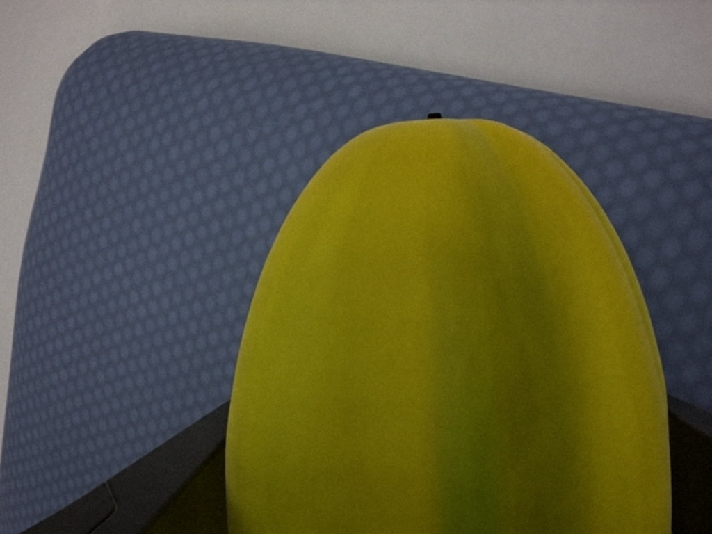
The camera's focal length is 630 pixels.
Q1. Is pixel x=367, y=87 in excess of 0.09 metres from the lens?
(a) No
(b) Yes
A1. (b) Yes

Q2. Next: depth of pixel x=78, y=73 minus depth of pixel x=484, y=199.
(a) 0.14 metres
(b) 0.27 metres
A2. (a) 0.14 metres

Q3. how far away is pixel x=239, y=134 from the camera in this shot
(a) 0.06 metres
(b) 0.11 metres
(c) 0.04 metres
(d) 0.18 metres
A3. (d) 0.18 metres

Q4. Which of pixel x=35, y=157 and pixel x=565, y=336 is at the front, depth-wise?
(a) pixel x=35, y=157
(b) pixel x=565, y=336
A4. (b) pixel x=565, y=336

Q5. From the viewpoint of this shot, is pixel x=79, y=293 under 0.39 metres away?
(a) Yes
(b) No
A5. (a) Yes

